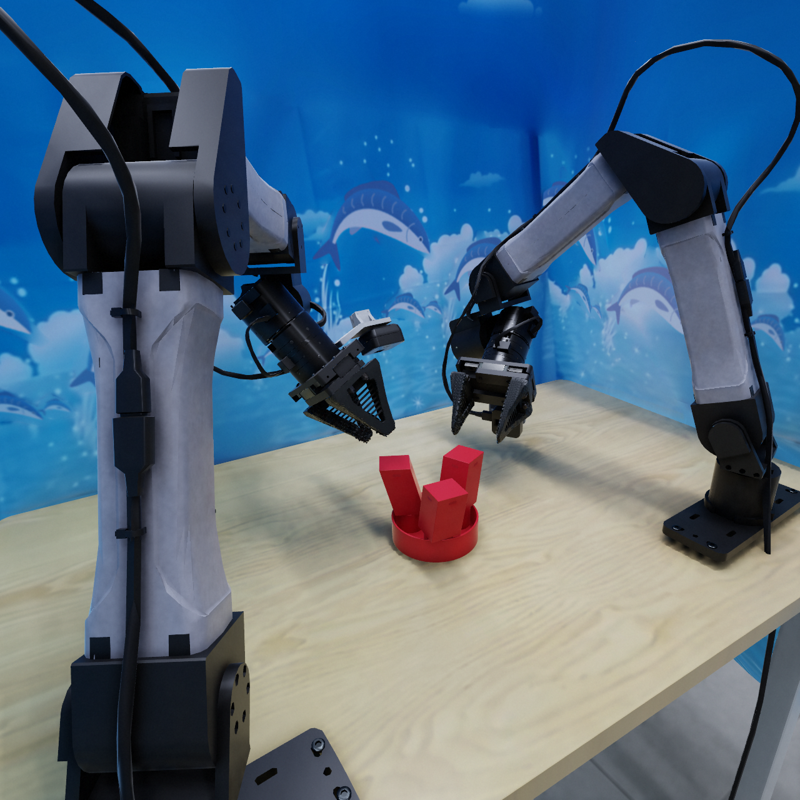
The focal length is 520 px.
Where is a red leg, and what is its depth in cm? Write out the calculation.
Pixel: (404, 490)
Edge pixels: (391, 455), (411, 514)
Size in the image = √((411 - 391)² + (514 - 455)²) = 62 px
True size ≈ 7.2 cm
Distance = focal length × true size / size in the image = 520 × 7.2 / 62 = 60.4 cm
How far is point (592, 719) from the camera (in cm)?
39.6
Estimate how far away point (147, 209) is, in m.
0.26
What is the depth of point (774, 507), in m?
0.61
